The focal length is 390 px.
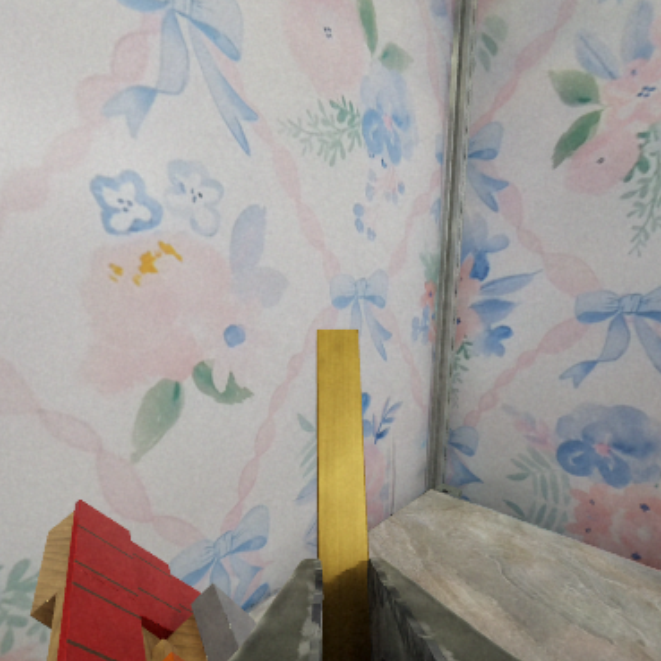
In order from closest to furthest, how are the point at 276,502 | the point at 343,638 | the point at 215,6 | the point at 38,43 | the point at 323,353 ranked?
the point at 343,638, the point at 323,353, the point at 38,43, the point at 215,6, the point at 276,502

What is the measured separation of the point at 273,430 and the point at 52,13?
440 millimetres

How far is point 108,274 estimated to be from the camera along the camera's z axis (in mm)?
351

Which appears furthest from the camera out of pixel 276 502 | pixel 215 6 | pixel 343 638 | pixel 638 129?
pixel 638 129

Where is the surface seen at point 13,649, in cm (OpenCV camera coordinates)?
(-26.7, 26.7, 28.8)

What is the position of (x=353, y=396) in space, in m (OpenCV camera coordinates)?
(0.004, 0.014, 0.078)

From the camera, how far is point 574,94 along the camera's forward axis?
0.670 meters

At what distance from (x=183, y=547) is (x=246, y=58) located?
543 mm

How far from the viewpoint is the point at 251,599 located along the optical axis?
0.479 metres

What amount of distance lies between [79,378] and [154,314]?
0.090 m

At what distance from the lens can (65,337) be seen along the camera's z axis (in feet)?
1.062

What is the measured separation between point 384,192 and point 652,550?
69.6 centimetres

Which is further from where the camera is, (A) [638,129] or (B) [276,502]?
(A) [638,129]

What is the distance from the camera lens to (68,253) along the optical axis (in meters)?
0.328

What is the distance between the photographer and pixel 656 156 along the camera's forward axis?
0.604m

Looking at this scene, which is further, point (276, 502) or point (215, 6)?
point (276, 502)

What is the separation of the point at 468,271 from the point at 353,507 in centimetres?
77.3

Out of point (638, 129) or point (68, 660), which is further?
point (638, 129)

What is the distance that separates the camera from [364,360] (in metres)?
0.642

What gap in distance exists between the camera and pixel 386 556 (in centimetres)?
54.2

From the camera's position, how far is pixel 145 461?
37.4cm

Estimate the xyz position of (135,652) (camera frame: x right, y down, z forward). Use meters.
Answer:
(-0.064, 0.105, 0.114)

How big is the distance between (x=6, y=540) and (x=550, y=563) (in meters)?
0.648
